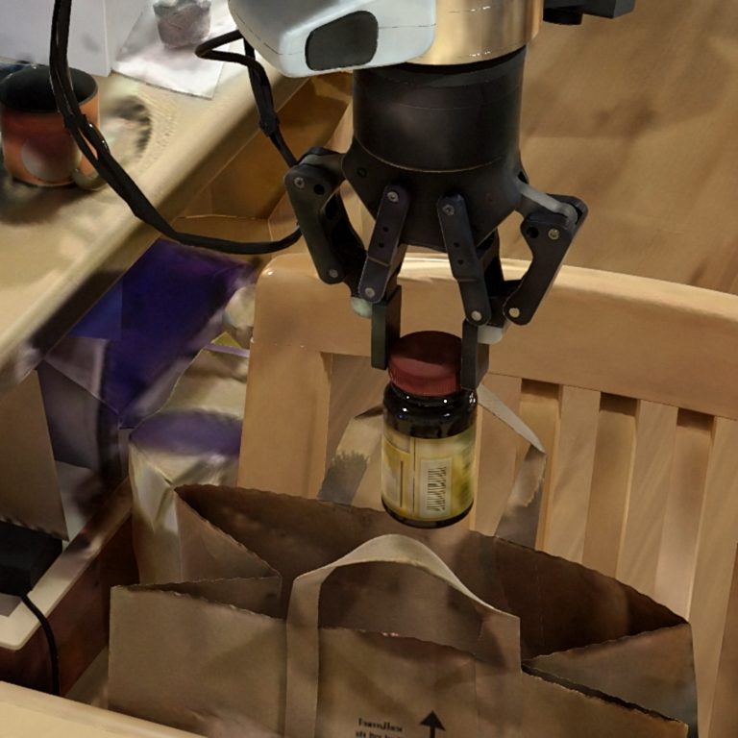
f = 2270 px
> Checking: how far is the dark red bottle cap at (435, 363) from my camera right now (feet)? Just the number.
3.5
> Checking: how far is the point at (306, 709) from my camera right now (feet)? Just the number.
3.7
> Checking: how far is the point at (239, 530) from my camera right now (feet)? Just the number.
4.0
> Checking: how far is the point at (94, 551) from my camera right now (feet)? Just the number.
7.4
